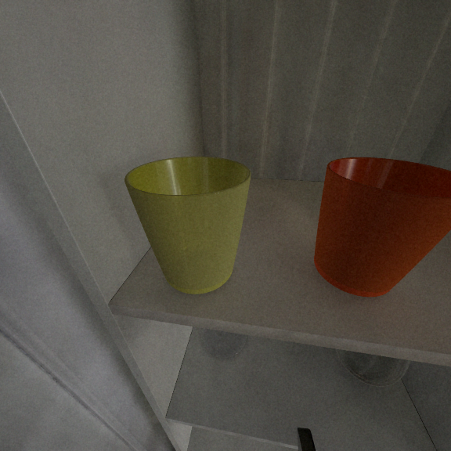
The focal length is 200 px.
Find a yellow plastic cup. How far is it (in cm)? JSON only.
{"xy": [189, 250], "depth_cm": 11.5}
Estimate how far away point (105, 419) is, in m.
0.436
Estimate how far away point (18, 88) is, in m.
0.080
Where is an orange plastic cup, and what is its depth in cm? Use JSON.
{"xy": [384, 228], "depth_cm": 10.8}
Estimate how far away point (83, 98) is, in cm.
10.9
